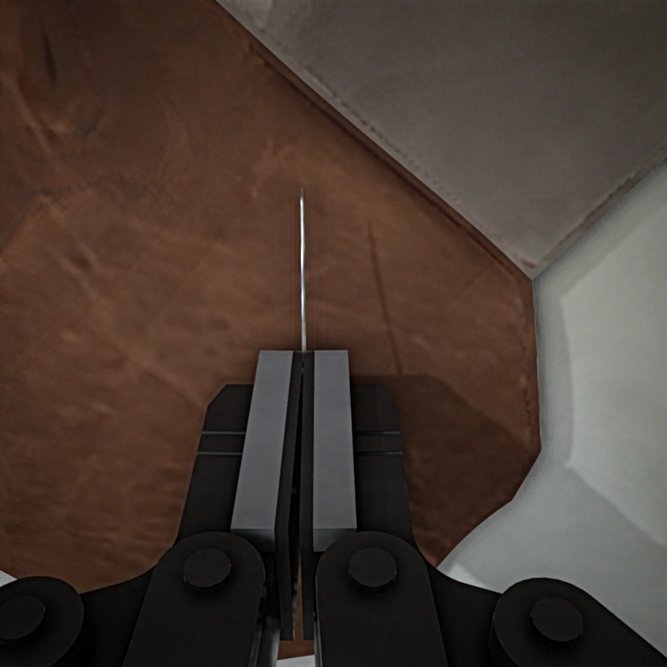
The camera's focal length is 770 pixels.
Of the surface at x=636, y=6 and the surface at x=144, y=627, the one with the larger depth is the surface at x=636, y=6.
The camera depth at the pin @ x=301, y=209 is 112 mm.
Of the surface at x=339, y=9 and the surface at x=163, y=584, the more distant from the viewpoint is the surface at x=339, y=9.
From the lens, the surface at x=551, y=463 is about 145 mm away.
The z-distance from the camera to the surface at x=351, y=296 is 128 mm.
